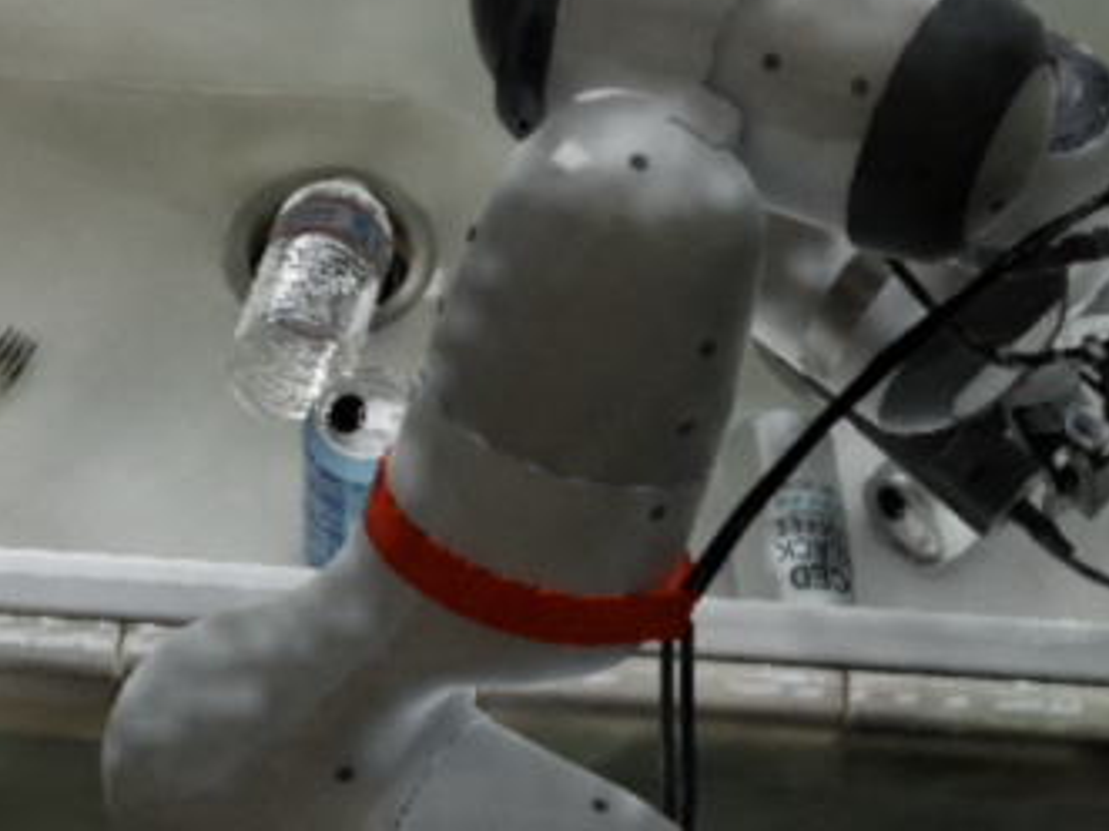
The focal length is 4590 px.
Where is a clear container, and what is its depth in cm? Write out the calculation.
Location: (283, 370)
Edges: (253, 284), (371, 324)
Apparent size = √((371 - 253)² + (324 - 284)²) = 125 px
Actual size ≈ 6.3 cm
Distance = focal length × actual size / apparent size = 4590 × 6.3 / 125 = 231.3 cm
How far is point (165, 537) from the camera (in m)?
2.318
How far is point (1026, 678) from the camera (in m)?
1.975
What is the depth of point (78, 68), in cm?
250.5
